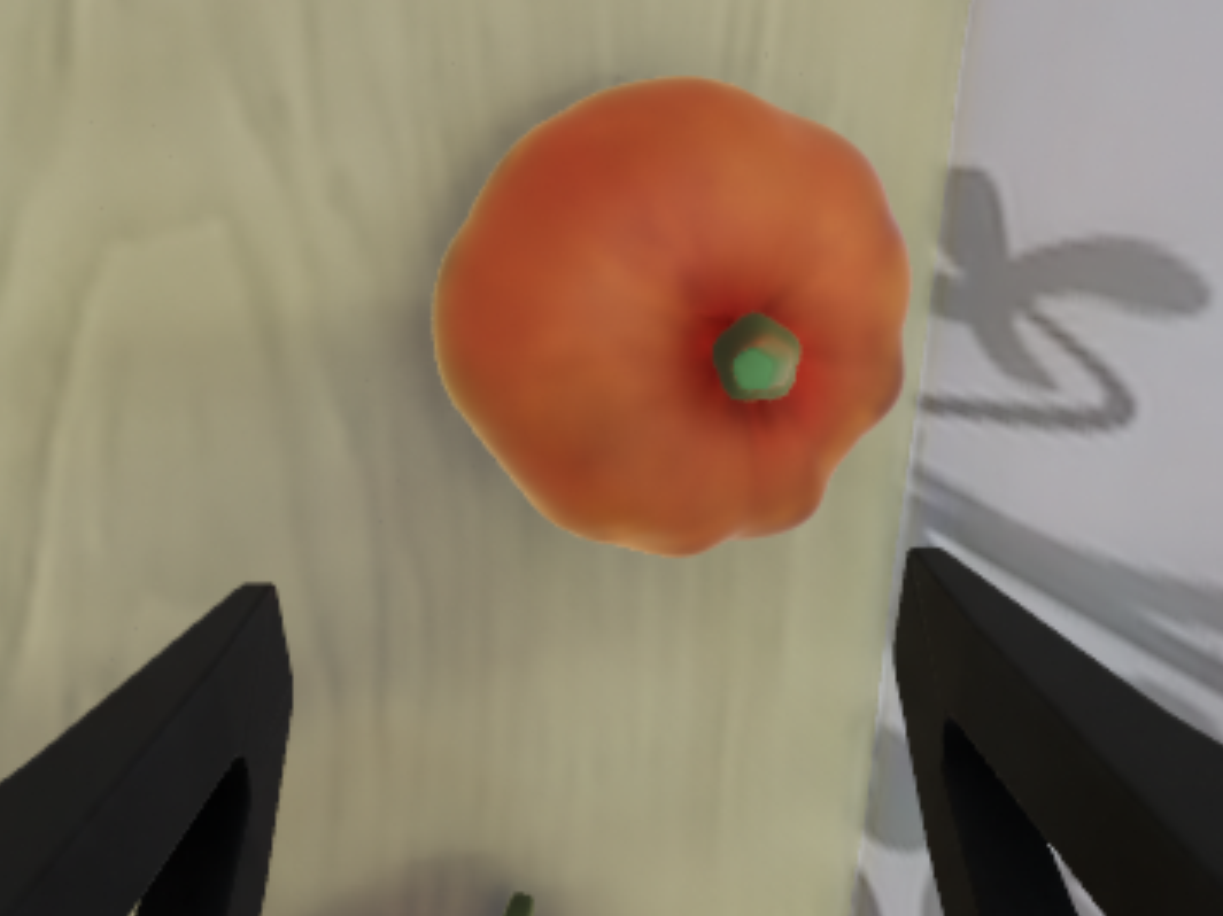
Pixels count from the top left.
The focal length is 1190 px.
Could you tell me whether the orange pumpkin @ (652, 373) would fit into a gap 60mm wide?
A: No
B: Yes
A
